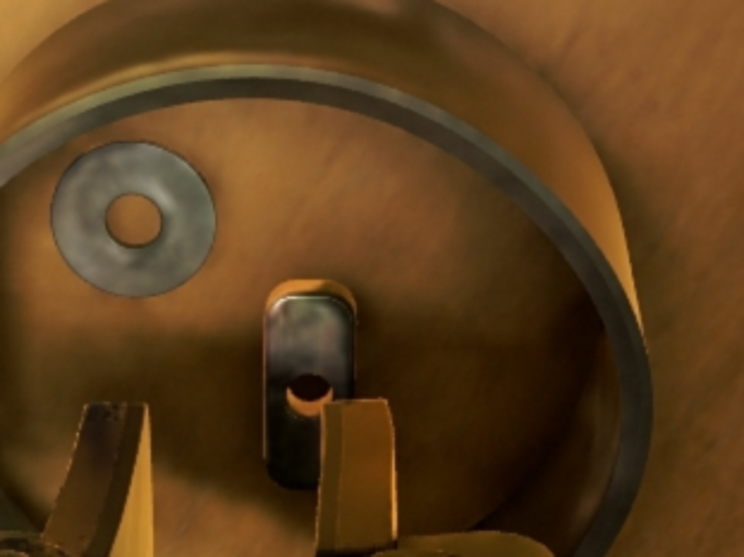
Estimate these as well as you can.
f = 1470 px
Measured across, the metal washer comes to 2 cm.
A string stretched from the metal slot nut at (307, 311) to the metal washer at (130, 158) would measure 3 cm.
